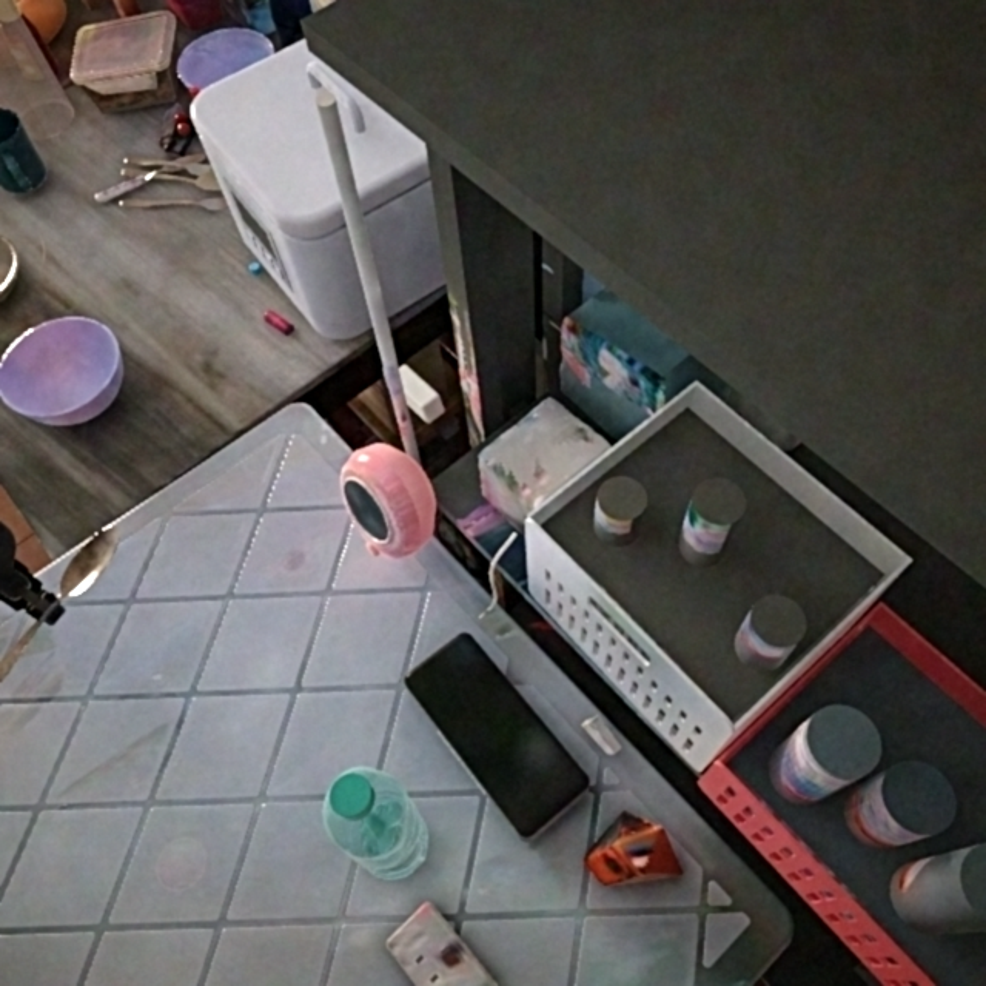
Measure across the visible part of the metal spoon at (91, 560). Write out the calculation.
Real size ≈ 8.2 cm
Edge pixels: (61, 591), (120, 532)
Size in the image = sqrt((120 - 61)^2 + (591 - 532)^2) = 83 px
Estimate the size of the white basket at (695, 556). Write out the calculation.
Real size ≈ 25.8 cm
Edge pixels: (602, 456), (807, 668)
Size in the image = sqrt((807 - 602)^2 + (668 - 456)^2) = 295 px
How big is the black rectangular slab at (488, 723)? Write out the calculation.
Real size ≈ 19.9 cm
Edge pixels: (434, 652), (560, 816)
Size in the image = sqrt((560 - 434)^2 + (816 - 652)^2) = 207 px
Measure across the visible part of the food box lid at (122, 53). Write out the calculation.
Real size ≈ 15.0 cm
Edge pixels: (74, 59), (172, 48)
Size in the image = sqrt((172 - 74)^2 + (59 - 48)^2) = 99 px
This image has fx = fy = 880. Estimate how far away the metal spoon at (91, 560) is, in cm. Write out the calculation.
Distance = focal length * real size / size in the image = 880 * 8.2 / 83 = 86.9 cm
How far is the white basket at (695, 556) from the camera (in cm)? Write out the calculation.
Distance = focal length * real size / size in the image = 880 * 25.8 / 295 = 77.0 cm
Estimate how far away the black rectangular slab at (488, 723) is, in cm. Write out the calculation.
Distance = focal length * real size / size in the image = 880 * 19.9 / 207 = 84.6 cm
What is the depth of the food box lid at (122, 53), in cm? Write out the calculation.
Distance = focal length * real size / size in the image = 880 * 15.0 / 99 = 133.3 cm
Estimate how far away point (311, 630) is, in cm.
95.8
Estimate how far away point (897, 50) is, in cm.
43.5
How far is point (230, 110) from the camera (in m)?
1.043
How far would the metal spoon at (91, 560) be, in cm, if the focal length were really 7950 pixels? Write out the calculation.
Distance = focal length * real size / size in the image = 7950 * 8.2 / 83 = 785.4 cm
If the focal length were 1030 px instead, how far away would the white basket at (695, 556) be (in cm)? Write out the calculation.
Distance = focal length * real size / size in the image = 1030 * 25.8 / 295 = 90.1 cm
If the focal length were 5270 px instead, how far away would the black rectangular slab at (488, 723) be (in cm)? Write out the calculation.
Distance = focal length * real size / size in the image = 5270 * 19.9 / 207 = 506.6 cm
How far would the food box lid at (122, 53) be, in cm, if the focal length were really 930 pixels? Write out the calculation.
Distance = focal length * real size / size in the image = 930 * 15.0 / 99 = 140.9 cm
